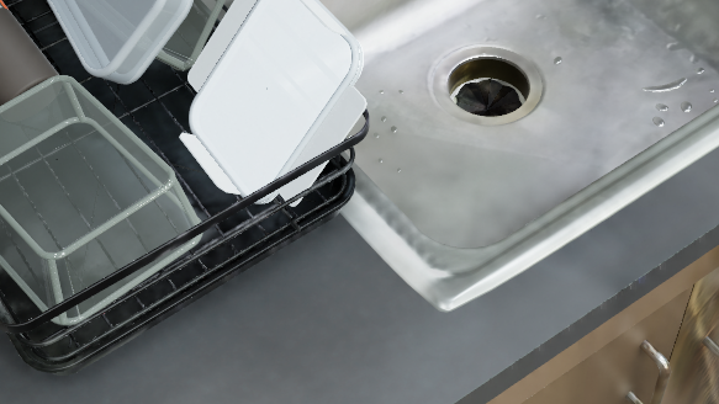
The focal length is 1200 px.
between the surface at (712, 314) and the dark flask @ (12, 67) which is further from camera

the surface at (712, 314)

between the surface at (313, 338) and the surface at (636, 60) which is further from camera

the surface at (636, 60)

Please tell me the depth of the white lid @ (259, 126) as seen from the camera. No need to be exact.

approx. 94 centimetres

Tell me the distance from the camera to the surface at (329, 227). No need to be exact.

approx. 98 centimetres

From where this photo was taken, how far away is the surface at (202, 245)? No need to be exact.

approx. 92 centimetres

What's the depth to the surface at (599, 259)? No need to be exact.

approx. 95 centimetres

The surface at (194, 299) closer than 39 centimetres to the lens? True or false?

false

